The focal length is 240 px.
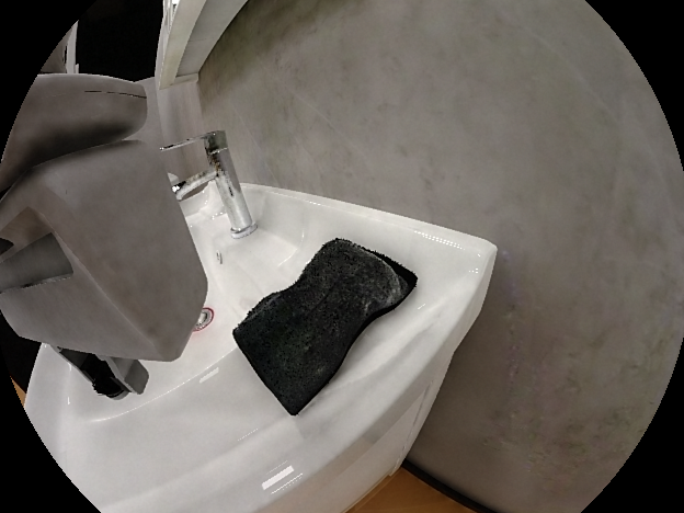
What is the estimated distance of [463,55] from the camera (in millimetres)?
125

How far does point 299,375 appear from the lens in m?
0.142

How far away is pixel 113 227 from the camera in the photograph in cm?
4.0

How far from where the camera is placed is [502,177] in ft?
0.505

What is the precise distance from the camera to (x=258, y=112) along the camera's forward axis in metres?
0.371

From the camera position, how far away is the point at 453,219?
0.206 metres

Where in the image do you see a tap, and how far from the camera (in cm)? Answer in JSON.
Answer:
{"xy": [212, 140], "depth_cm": 32.3}

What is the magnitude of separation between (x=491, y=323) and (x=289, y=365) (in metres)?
0.201

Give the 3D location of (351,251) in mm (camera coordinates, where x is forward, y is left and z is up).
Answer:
(214, -8, 4)

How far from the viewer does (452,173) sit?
0.612 ft

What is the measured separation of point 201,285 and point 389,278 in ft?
0.466

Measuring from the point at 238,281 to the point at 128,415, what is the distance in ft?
0.838

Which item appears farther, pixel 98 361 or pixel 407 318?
pixel 407 318

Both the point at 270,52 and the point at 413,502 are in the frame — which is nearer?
the point at 270,52

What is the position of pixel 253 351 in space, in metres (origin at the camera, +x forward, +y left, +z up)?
(0.159, 0.064, -0.069)

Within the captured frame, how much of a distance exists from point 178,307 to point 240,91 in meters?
0.504

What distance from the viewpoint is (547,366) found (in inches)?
6.69

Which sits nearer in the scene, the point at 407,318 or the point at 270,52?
the point at 407,318
